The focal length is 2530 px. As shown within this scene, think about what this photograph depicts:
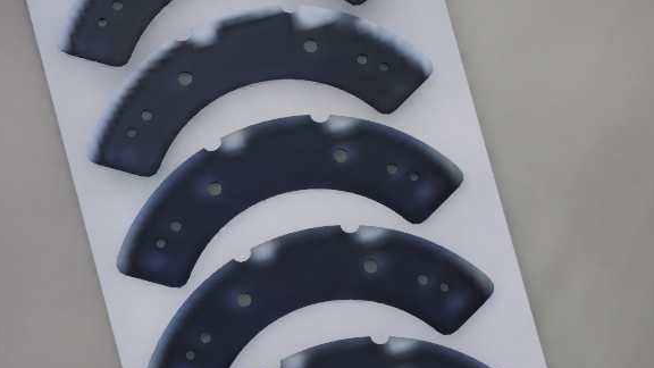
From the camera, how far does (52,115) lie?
0.441m

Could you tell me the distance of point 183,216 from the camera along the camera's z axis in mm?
437

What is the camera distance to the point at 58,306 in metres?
0.437

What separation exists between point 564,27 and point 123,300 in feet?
0.300

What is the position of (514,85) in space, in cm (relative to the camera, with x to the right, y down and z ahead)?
(3.3, -1.7, 44.7)

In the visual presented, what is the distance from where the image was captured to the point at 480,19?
1.469ft

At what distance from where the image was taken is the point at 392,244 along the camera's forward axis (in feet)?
1.439

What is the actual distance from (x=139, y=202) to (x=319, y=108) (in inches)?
1.40

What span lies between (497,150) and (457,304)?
0.029 m

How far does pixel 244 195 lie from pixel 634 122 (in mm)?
70

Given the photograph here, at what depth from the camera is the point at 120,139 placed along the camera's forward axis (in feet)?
1.437

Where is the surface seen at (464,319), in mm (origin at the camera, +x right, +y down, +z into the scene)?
(24, 23, 438)

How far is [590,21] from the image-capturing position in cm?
44.9

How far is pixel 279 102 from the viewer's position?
17.40 inches

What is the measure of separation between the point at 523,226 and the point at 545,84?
2.5cm

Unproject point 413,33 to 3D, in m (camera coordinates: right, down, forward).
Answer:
(0.015, -0.026, 0.445)

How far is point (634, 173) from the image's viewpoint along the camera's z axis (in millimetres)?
446

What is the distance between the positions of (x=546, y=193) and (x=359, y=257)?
0.035 metres
